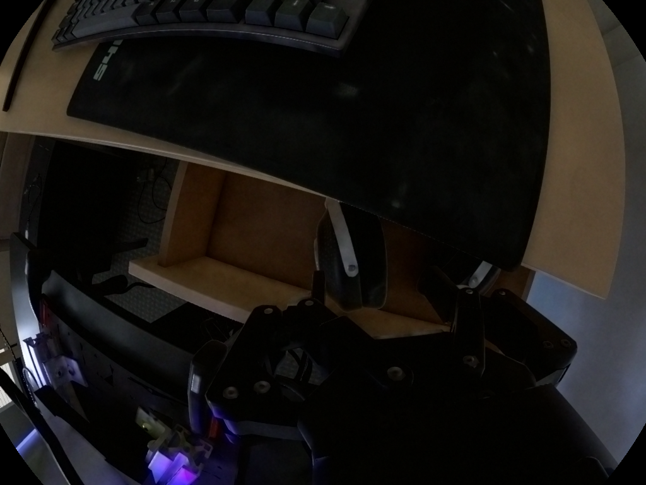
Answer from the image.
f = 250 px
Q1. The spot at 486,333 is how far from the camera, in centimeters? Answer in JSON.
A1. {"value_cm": 11.2}

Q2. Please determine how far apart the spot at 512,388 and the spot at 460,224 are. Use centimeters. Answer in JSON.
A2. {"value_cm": 9.5}

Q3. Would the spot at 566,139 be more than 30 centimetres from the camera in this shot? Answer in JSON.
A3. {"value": false}

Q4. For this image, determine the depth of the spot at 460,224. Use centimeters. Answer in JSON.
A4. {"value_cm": 13.0}

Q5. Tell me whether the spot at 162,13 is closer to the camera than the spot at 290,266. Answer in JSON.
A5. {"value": true}

